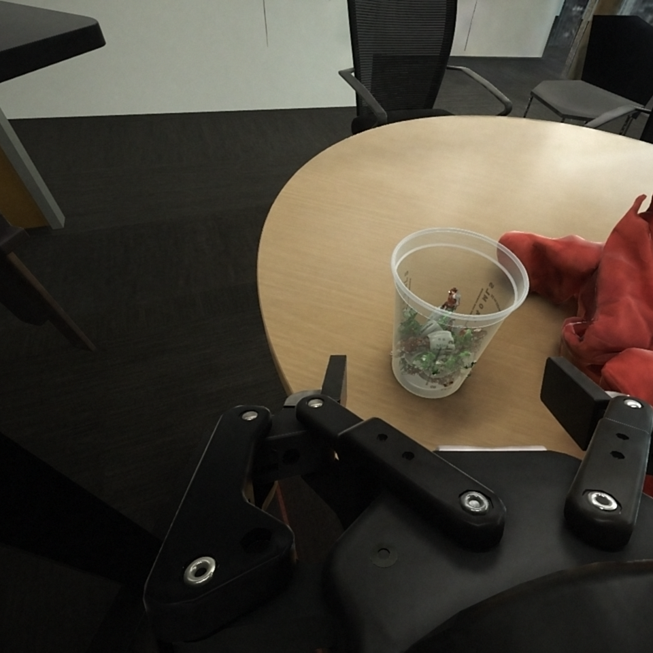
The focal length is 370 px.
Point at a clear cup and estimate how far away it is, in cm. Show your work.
Position in the image: (439, 267)
Edge pixels: (391, 364), (487, 236)
Span in the image = √((487 − 391)² + (364 − 236)²) = 160 px
Real span ≈ 12.5 cm
Distance from the camera = focal length × real span ÷ span in the image = 370 × 12.5 ÷ 160 = 28.9 cm
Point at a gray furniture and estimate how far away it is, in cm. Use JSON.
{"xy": [585, 98], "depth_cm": 161.8}
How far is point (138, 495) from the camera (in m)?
0.896
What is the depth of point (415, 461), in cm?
8.3
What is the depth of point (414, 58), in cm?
139.7
